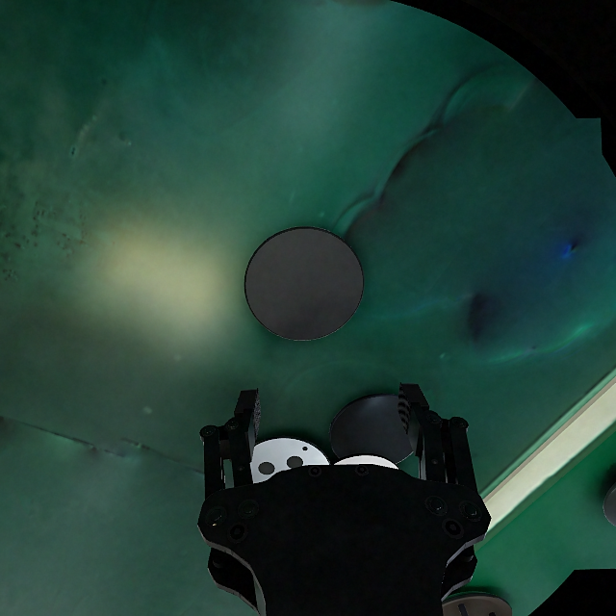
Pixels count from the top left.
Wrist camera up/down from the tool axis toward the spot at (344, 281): Up.
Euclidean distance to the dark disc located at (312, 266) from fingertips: 67 millimetres.
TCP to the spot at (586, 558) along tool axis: 35 millimetres.
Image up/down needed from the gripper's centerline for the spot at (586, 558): Down.
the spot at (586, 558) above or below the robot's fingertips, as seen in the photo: Below.
